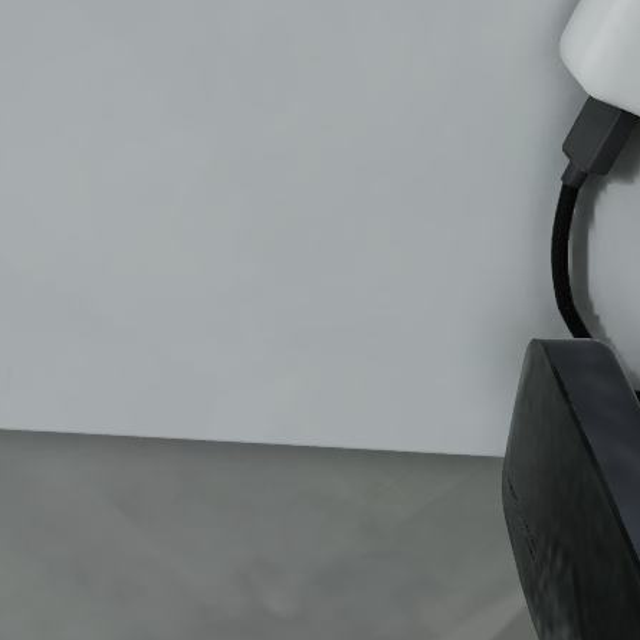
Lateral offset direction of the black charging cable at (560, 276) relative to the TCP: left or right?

right

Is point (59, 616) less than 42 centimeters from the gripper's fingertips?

yep

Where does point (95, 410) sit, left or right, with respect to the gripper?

left

